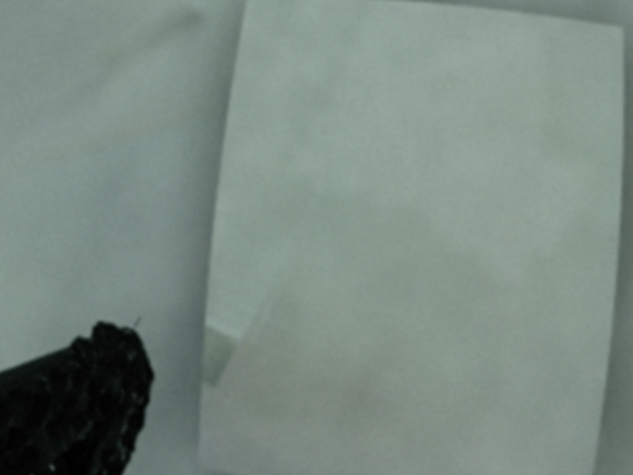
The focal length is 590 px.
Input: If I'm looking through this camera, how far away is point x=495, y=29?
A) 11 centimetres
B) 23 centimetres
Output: A
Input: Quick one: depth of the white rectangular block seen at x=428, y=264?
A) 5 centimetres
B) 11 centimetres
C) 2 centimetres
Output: B
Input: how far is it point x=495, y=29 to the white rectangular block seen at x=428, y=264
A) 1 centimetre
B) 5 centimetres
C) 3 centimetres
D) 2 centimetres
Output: B
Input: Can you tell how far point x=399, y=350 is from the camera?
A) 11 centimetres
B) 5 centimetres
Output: A
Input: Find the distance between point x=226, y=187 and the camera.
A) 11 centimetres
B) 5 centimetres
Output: A
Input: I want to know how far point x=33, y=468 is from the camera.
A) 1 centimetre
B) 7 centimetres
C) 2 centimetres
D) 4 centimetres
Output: B
